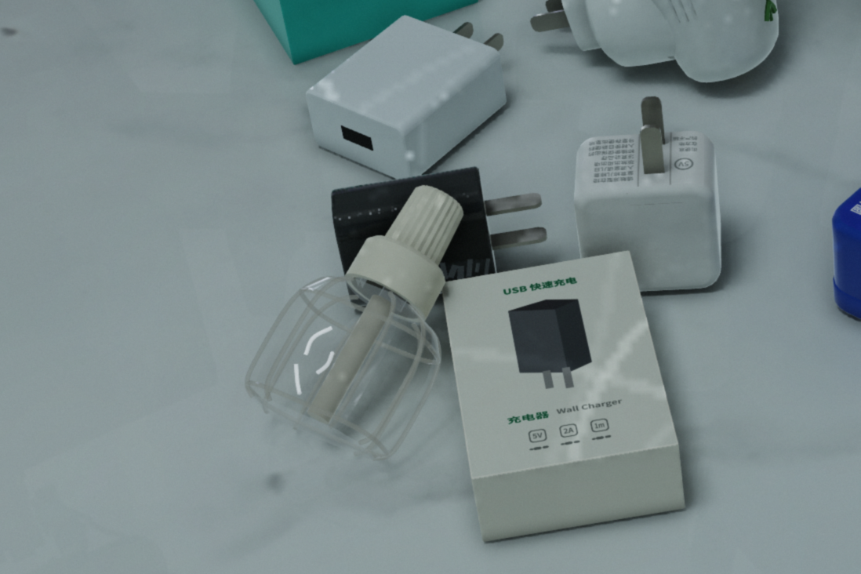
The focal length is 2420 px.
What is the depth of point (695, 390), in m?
0.655
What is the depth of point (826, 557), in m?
0.603
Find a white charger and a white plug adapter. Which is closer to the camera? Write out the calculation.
White charger: at (426, 72), depth ≈ 74.7 cm
White plug adapter: at (677, 176), depth ≈ 66.2 cm
Comparison: 66.2 < 74.7
Answer: white plug adapter
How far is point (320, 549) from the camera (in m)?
0.633
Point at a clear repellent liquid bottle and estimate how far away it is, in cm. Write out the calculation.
Position in the image: (328, 340)
Edges: (274, 322), (424, 404)
Apparent span = √((424 − 274)² + (404 − 322)²) = 171 px
Actual span ≈ 4.7 cm
Depth = focal length × actual span / apparent span = 2420 × 4.7 / 171 = 66.5 cm
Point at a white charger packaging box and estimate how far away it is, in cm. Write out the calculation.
Position in the image: (546, 392)
Edges: (461, 412), (661, 378)
Apparent span = √((661 − 461)² + (412 − 378)²) = 203 px
Actual span ≈ 5.3 cm
Depth = focal length × actual span / apparent span = 2420 × 5.3 / 203 = 63.2 cm
